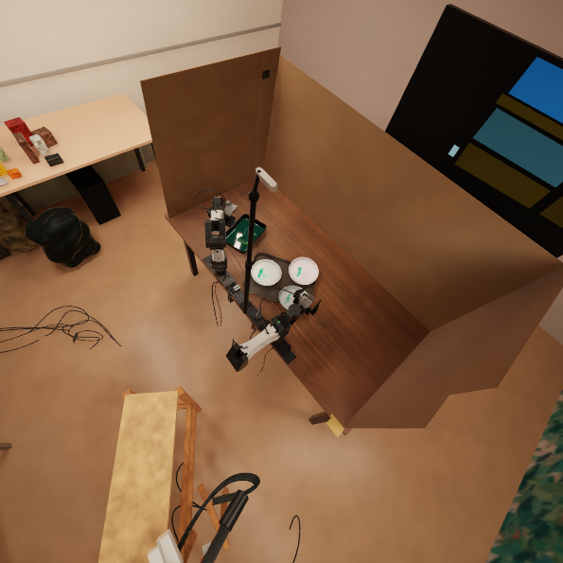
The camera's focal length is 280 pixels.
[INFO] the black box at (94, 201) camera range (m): 2.41
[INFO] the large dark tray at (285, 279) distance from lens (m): 1.73
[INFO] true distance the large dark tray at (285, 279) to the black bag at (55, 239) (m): 1.73
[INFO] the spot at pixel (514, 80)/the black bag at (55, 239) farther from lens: black bag at (55, 239)
